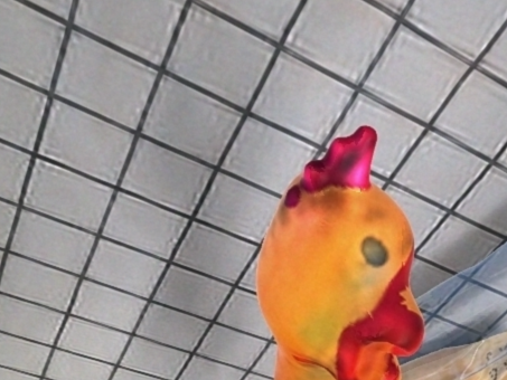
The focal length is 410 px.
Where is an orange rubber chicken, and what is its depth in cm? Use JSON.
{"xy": [330, 316], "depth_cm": 10.1}
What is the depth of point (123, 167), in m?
0.24
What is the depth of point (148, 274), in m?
0.28
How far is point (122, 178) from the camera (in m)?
0.24
